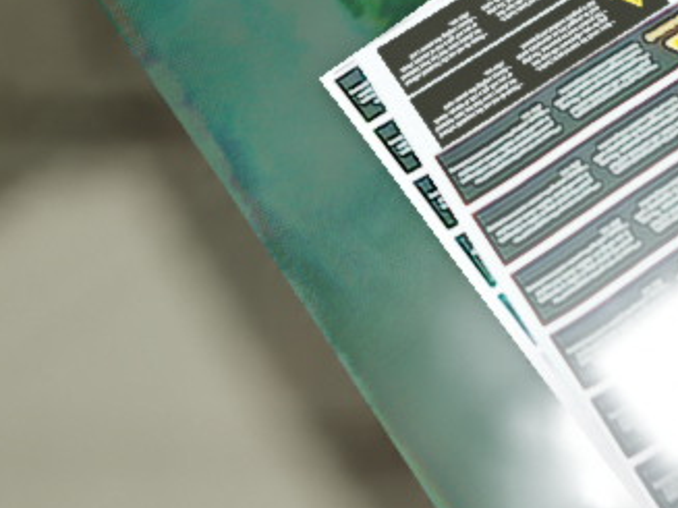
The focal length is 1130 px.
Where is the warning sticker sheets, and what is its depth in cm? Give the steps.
Position in the image: (550, 40)
Opposite edges: (523, 27), (555, 76)
Size in pixels = √((555 − 523)² + (76 − 27)²) = 59 px
Physical size ≈ 2.5 cm
Distance from the camera = focal length × physical size ÷ size in pixels = 1130 × 2.5 ÷ 59 = 47.9 cm
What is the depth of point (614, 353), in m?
0.410
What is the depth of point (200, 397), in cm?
119.5
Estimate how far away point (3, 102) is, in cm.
133.4
